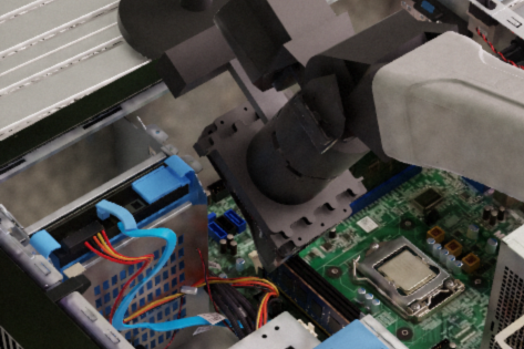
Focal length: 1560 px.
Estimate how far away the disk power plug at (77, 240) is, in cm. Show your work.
Actual size: about 2.8 cm
Endpoints: (63, 249), (102, 226)
Size in pixels = sqrt((102 - 63)^2 + (249 - 226)^2) = 45 px
Depth = focal length * actual size / size in pixels = 1560 * 2.8 / 45 = 97.1 cm
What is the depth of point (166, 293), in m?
1.046
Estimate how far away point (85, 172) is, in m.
1.073
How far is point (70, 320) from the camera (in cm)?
90.5
